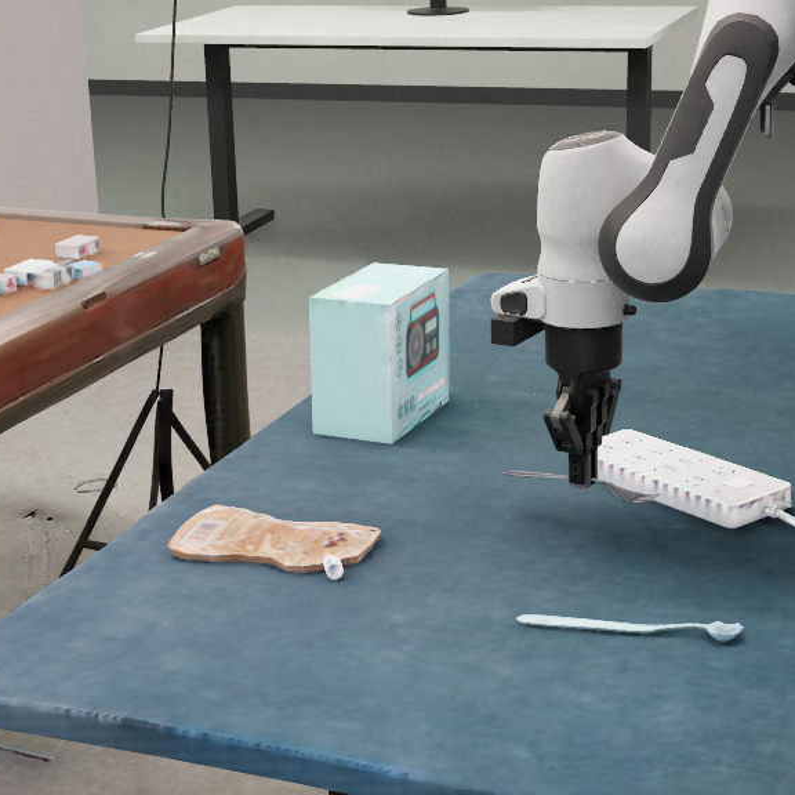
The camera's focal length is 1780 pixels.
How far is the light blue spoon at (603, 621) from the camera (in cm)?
155.9
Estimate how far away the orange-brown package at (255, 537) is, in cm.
182.7
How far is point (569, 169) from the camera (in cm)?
165.3
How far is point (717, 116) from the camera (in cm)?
152.6
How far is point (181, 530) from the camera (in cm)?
179.5
